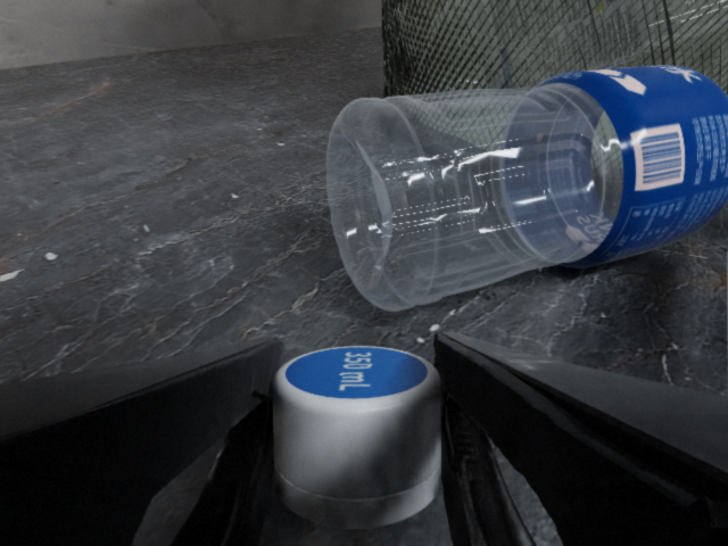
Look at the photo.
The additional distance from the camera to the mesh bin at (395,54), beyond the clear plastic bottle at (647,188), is 114 millimetres.
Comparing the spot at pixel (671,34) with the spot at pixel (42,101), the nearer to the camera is the spot at pixel (671,34).
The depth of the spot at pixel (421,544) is 100 millimetres.
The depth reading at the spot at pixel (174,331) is 146 millimetres.
